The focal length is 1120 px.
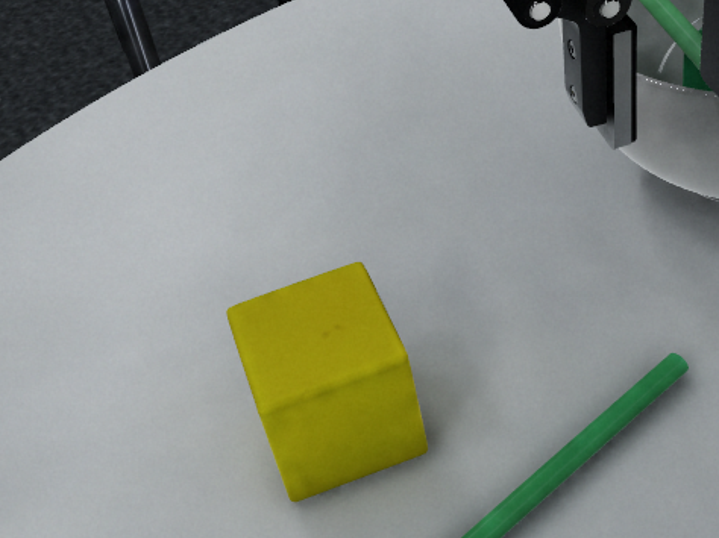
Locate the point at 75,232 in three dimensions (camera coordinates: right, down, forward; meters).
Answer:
(-0.128, -0.016, 0.501)

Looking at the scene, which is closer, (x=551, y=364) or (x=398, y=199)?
(x=551, y=364)

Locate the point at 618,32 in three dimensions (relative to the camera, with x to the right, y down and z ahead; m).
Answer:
(0.065, -0.060, 0.285)

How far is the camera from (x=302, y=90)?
1.816ft

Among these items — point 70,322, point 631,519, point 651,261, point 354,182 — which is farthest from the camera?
point 354,182

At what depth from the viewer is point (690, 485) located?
0.358m

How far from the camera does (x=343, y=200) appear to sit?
0.486 metres

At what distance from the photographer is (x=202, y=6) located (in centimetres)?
213.7

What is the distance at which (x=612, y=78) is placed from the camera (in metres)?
0.294

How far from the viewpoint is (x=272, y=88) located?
0.559m

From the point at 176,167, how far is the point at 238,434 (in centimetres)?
16.8

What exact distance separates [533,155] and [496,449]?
0.514ft

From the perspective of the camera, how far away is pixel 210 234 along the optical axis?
0.485 m

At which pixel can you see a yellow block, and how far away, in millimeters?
(334,402), 350 millimeters

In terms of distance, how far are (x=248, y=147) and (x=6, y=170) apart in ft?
0.402

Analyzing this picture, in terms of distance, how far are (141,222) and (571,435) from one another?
220 millimetres

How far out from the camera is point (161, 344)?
44.1 centimetres

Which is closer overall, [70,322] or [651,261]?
[651,261]
